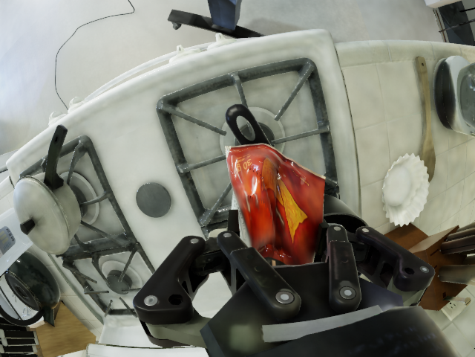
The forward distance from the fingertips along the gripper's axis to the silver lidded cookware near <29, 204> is 0.079 metres.
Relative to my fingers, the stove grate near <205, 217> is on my left.
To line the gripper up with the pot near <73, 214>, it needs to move 0.316 metres left.
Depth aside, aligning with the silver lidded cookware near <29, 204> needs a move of 0.380 metres left and 0.035 metres down.
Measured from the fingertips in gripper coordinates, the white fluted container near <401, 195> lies 0.334 metres right, 0.061 metres down and 0.189 metres forward.
